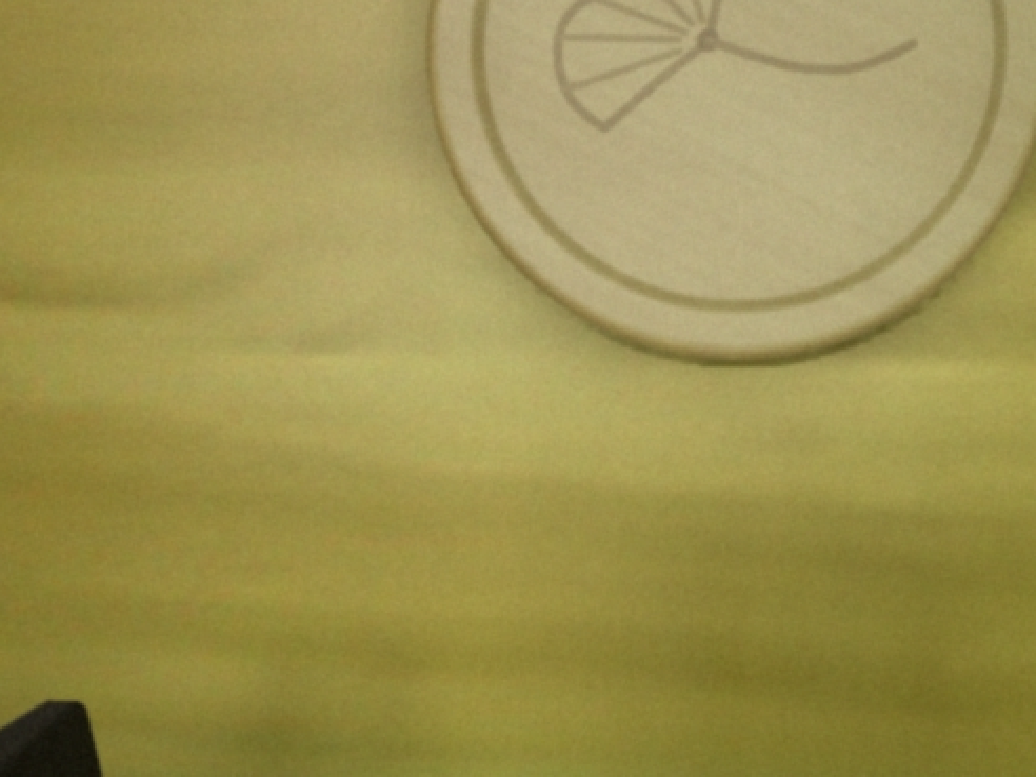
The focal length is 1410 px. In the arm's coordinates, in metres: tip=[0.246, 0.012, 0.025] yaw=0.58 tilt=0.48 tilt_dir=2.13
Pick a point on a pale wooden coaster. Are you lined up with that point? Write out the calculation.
Pale wooden coaster: pixel (630, 30)
Spot straight below the gripper: (707, 594)
Offset right in the picture ≈ -0.009 m
Offset up in the picture ≈ 0.070 m
Picture right, in the arm's axes = (cos(yaw), sin(yaw)) = (cos(0.58), sin(0.58)) = (0.836, 0.548)
Picture up, in the arm's axes = (-sin(yaw), cos(yaw)) = (-0.548, 0.836)
Move = offset right * picture right + offset up * picture up = -0.009 * (0.836, 0.548) + 0.070 * (-0.548, 0.836) = (-0.046, 0.054) m
Goal = tip + move = (0.246, 0.012) + (-0.046, 0.054) = (0.200, 0.066) m
Length of the move = sqrt((-0.046)^2 + 0.054^2) = 0.071 m
Lined up (within 0.02 m)? 0.071 >= 0.02, so no
